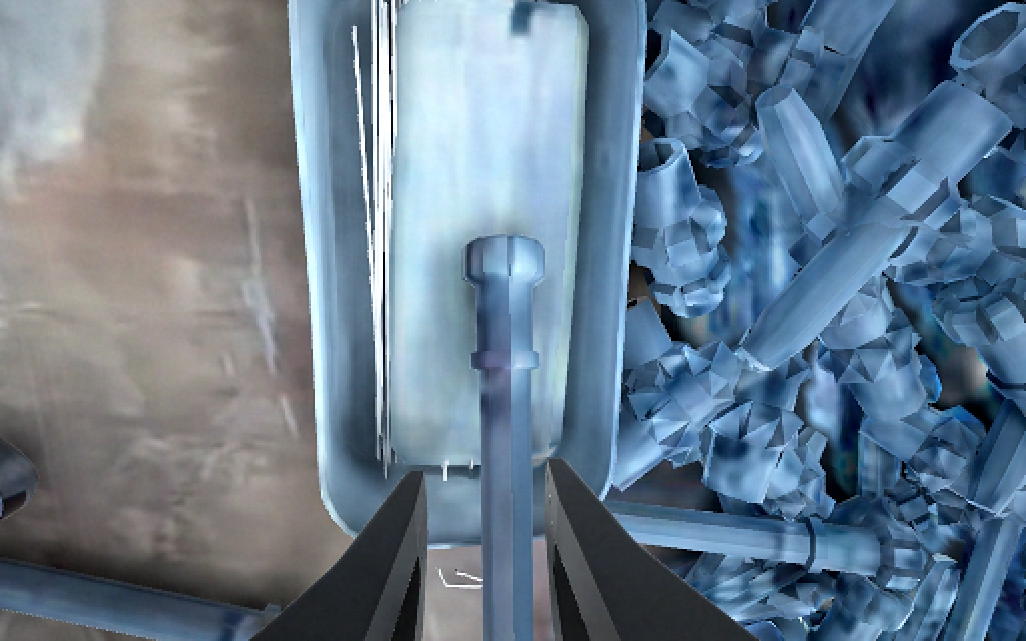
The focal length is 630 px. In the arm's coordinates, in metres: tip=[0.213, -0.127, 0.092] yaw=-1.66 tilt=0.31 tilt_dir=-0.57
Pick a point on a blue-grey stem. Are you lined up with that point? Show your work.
Blue-grey stem: at (503, 479)
Where the gripper would land: (462, 421)
Offset right in the image ≈ 0.005 m
Offset up in the image ≈ -0.002 m
Image right, in the arm's axes = (cos(yaw), sin(yaw)) = (cos(-1.66), sin(-1.66)) = (-0.089, -0.996)
Image up, in the arm's axes = (-sin(yaw), cos(yaw)) = (0.996, -0.089)
Move = offset right × image right + offset up × image up = 0.005 × (-0.089, -0.996) + (-0.002) × (0.996, -0.089) = (-0.002, -0.005) m
New position = tip + move = (0.213, -0.127) + (-0.002, -0.005) = (0.211, -0.132) m
Length of the move = √((-0.002)² + (-0.005)²) = 0.005 m
Lined up (within 0.02 m)? 0.005 < 0.02, so yes
